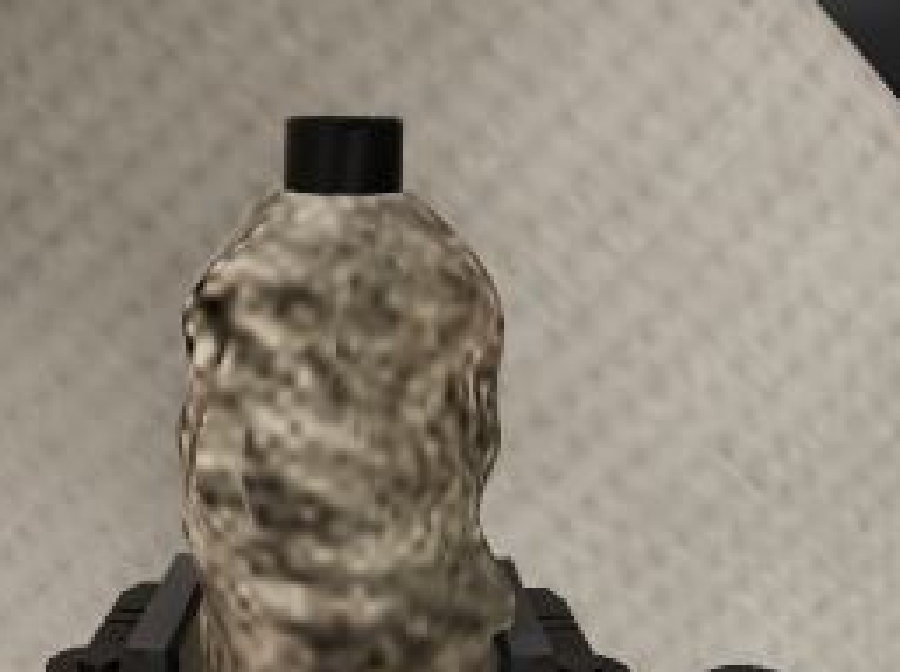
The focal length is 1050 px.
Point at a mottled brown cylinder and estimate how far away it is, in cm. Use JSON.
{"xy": [358, 428], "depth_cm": 10.9}
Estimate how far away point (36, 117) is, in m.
0.217
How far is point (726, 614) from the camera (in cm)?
24.0
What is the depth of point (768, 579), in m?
0.238
